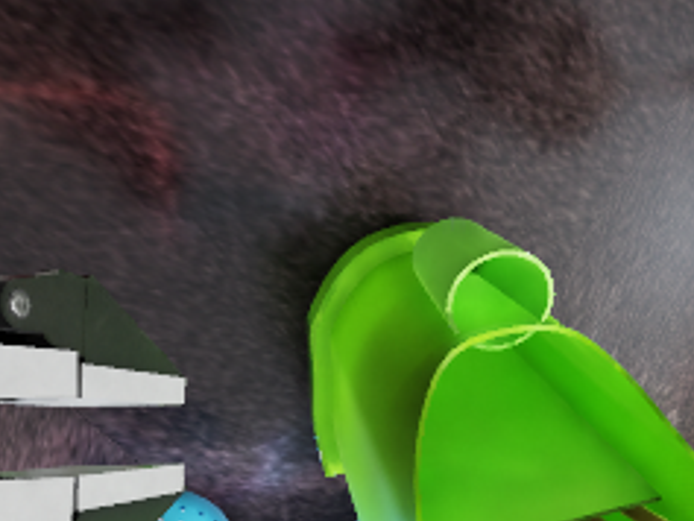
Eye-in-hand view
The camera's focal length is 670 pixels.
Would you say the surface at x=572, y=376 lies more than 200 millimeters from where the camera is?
Yes.
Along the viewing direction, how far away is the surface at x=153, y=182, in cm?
30.1 centimeters.
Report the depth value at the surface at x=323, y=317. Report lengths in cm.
31.2 centimeters.
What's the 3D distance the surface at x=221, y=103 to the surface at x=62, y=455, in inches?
6.8 inches.
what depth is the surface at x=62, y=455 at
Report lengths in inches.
12.8 inches.
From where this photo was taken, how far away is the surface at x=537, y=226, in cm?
34.0 centimeters.
